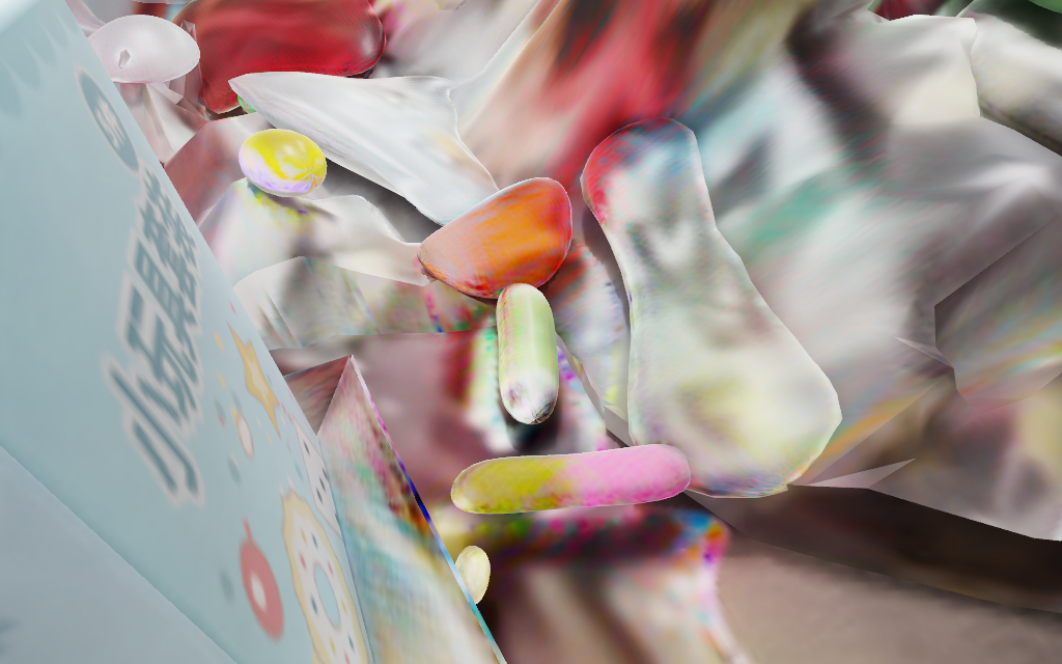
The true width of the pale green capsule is 11 mm.
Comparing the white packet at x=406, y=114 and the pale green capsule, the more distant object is the white packet.
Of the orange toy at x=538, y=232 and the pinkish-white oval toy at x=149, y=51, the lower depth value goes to the orange toy.
